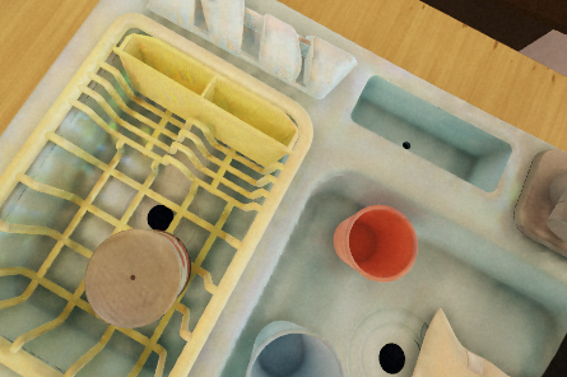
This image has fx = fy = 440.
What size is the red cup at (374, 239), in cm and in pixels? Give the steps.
Real size ~ 4.3 cm
Opposite edges: (351, 216), (407, 271)
Size in the image = sqrt((407 - 351)**2 + (271 - 216)**2) = 78 px
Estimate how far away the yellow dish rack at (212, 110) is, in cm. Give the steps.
Real size ~ 13.2 cm
Opposite edges: (14, 156), (236, 283)
Size in the image = sqrt((236 - 14)**2 + (283 - 156)**2) = 256 px
Distance = focal length * real size / size in the image = 440 * 13.2 / 256 = 22.7 cm
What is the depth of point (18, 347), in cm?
21.0
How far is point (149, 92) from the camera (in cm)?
27.2
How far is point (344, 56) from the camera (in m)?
0.25
